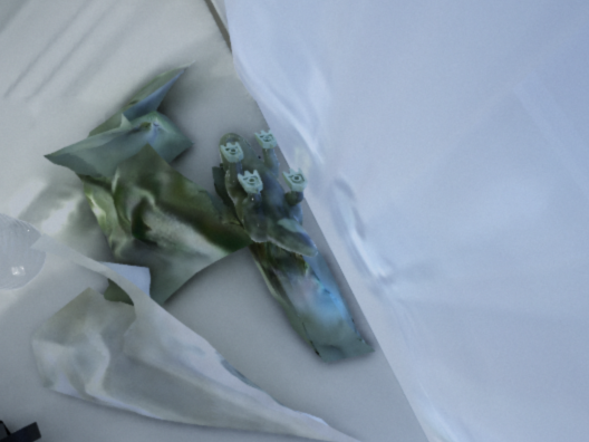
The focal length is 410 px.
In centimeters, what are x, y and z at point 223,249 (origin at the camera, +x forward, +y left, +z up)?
(32.9, 5.9, -2.3)

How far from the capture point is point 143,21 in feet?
1.355

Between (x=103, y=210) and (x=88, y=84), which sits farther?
(x=88, y=84)

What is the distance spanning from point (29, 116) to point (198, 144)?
0.582 feet

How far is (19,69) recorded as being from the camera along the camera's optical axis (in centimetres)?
39.4

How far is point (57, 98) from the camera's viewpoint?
1.279ft

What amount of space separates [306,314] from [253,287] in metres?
0.056

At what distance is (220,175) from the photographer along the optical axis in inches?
13.88

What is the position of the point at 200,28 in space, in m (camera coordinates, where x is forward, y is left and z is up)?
(0.415, 0.099, 0.199)

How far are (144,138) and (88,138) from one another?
1.74 inches

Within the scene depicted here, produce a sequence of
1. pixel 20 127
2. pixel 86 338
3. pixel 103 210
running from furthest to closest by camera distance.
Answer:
1. pixel 20 127
2. pixel 103 210
3. pixel 86 338

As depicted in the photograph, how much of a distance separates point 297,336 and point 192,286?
0.102m

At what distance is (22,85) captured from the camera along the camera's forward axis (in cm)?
39.1

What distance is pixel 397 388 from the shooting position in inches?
13.90

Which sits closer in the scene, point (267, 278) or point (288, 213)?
point (288, 213)

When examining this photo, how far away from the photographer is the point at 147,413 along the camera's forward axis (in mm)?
322

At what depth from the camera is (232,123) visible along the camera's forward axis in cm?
39.5
